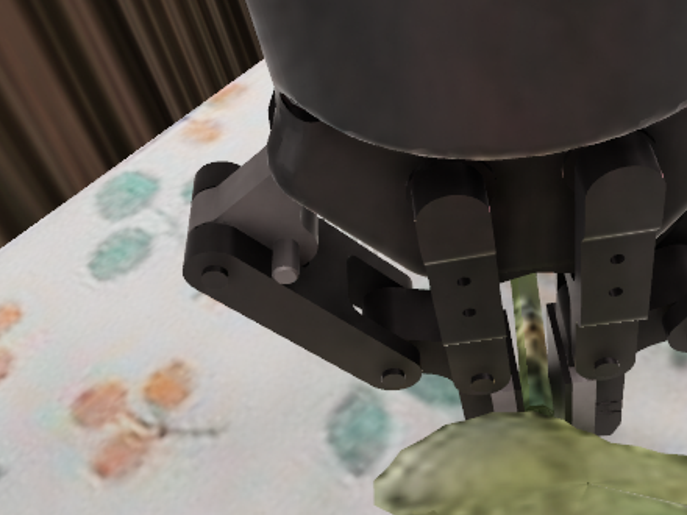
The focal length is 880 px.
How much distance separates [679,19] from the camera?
96mm

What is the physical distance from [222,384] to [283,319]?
0.509 ft

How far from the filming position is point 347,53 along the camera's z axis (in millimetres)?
103

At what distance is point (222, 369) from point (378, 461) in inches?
2.85

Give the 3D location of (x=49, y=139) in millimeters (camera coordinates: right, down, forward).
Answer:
(-228, -91, 669)

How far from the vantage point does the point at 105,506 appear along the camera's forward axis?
11.58 inches

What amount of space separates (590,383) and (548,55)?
0.11 meters

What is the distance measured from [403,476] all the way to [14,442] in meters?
0.20

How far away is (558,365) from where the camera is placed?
0.653 feet

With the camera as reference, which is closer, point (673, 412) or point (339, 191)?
point (339, 191)

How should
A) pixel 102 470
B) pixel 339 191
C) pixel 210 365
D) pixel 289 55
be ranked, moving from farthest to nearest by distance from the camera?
1. pixel 210 365
2. pixel 102 470
3. pixel 339 191
4. pixel 289 55

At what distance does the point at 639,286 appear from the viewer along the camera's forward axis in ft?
0.52

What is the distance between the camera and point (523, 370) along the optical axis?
9.07 inches

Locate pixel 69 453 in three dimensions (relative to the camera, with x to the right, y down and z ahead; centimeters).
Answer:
(-9.8, 7.0, 31.2)

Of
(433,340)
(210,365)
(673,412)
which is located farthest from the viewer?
(210,365)

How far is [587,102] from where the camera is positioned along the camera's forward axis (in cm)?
10.1

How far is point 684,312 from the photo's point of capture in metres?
0.17

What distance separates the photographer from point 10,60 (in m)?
0.62

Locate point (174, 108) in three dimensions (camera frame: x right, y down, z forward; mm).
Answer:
(-159, -140, 815)

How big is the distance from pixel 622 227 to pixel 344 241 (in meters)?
0.06

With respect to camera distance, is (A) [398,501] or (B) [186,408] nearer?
(A) [398,501]

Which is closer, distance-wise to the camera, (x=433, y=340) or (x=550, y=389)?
(x=433, y=340)
